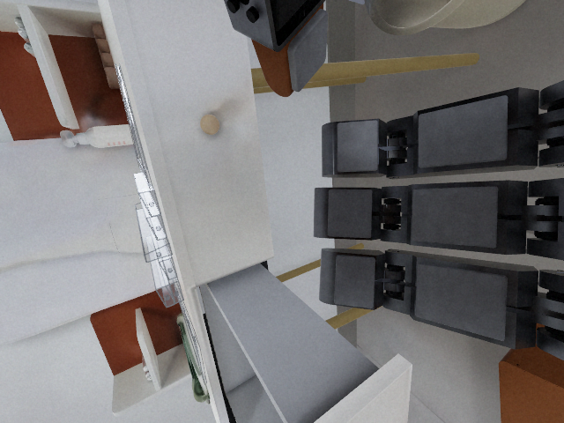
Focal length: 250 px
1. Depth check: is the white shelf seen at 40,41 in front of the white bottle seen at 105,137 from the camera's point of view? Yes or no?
Yes
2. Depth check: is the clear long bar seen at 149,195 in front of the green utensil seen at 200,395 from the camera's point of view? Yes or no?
Yes
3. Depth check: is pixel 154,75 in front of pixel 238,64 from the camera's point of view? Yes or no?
Yes
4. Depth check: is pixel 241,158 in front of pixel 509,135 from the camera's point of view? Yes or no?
No
